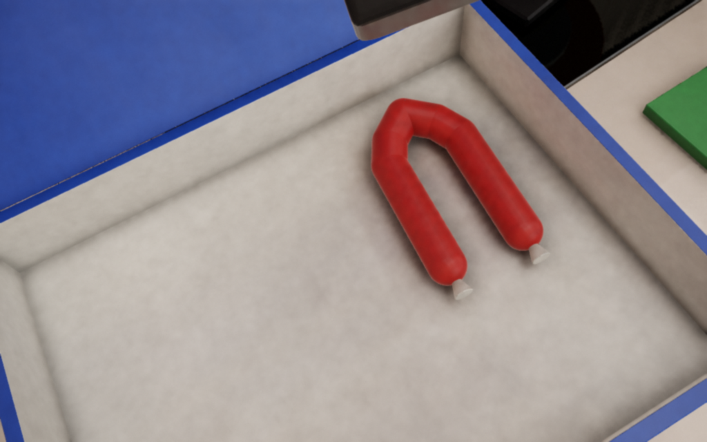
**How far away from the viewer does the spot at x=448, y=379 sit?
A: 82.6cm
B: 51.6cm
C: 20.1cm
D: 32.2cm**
C

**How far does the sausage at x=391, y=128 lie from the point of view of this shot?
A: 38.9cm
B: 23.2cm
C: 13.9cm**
B

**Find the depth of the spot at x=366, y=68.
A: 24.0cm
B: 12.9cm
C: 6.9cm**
A

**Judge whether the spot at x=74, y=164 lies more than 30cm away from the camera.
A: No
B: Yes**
A

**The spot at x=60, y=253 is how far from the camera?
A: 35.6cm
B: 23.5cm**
B

